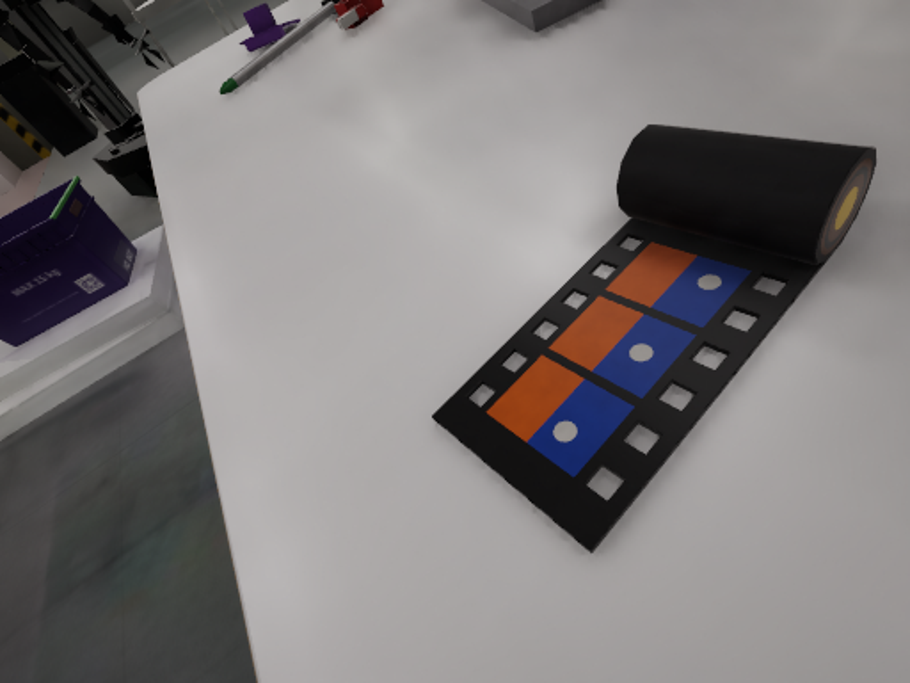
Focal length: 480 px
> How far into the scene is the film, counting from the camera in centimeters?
10.7 cm
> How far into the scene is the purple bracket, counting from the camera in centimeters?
52.1 cm
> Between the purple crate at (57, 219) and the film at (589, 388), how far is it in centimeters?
206.9 cm
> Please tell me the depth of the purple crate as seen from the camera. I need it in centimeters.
161.3 cm
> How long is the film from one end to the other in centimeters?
9.4 cm
